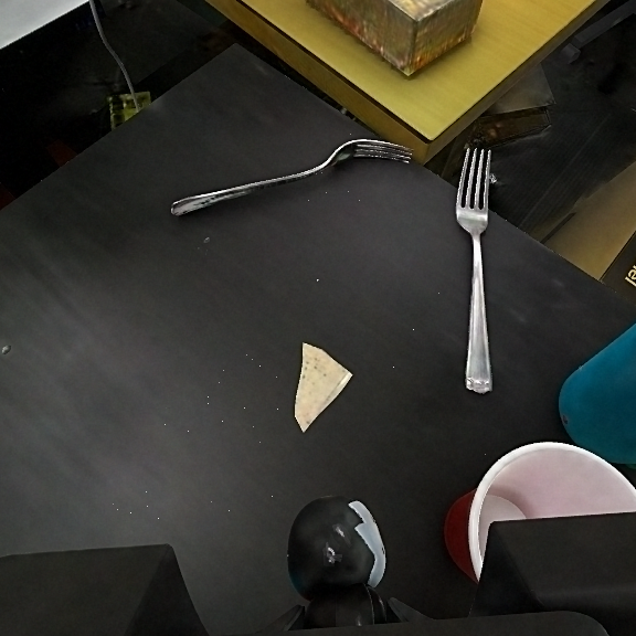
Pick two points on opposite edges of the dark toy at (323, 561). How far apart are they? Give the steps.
Real span ≈ 3.0 cm
Opposite edges: (288, 564), (385, 557)
Apparent span = √((385 − 288)² + (564 − 557)²) = 97 px
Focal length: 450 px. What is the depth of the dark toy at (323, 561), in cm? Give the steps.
Distance from the camera = focal length × real span ÷ apparent span = 450 × 3.0 ÷ 97 = 13.9 cm
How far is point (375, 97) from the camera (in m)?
0.36
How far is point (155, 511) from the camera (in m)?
0.26
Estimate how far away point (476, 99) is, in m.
0.37
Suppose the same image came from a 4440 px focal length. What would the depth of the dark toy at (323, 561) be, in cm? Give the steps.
Distance from the camera = focal length × real span ÷ apparent span = 4440 × 3.0 ÷ 97 = 137.3 cm
